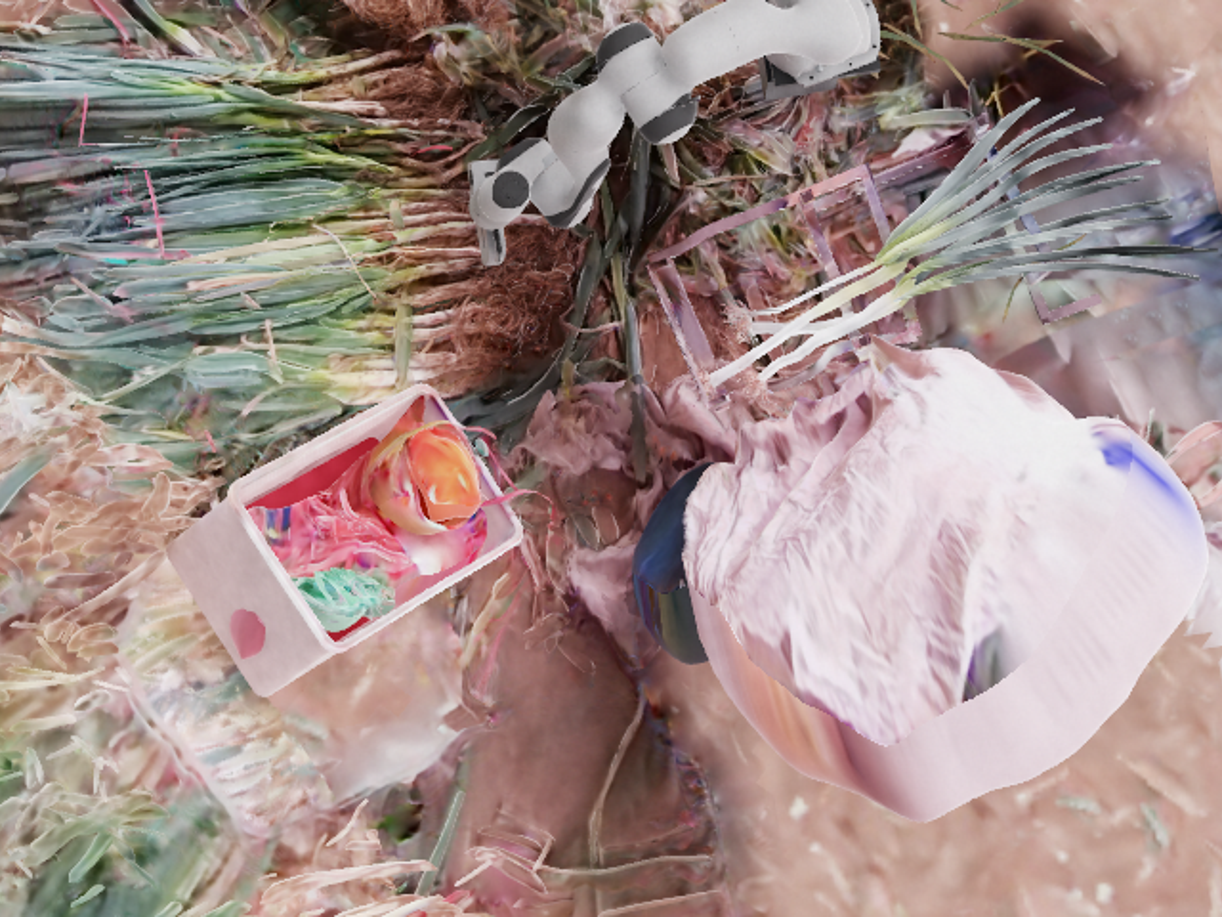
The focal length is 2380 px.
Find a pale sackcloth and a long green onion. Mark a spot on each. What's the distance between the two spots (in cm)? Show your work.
Pale sackcloth: at (919, 682), depth ≈ 423.7 cm
Long green onion: at (841, 297), depth ≈ 449.1 cm
Difference across the image ≈ 71.2 cm
Depth difference = 449.1 − 423.7 = 25.4 cm
Total distance = √(difference across the image² + depth difference²) = √(71.2² + 25.4²) = 75.6 cm
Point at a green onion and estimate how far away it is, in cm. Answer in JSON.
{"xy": [333, 256], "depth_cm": 462.0}
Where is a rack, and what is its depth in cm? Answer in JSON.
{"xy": [680, 312], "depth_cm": 454.6}
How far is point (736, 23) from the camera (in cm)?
406.5
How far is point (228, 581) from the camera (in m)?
4.259
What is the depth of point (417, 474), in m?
4.373
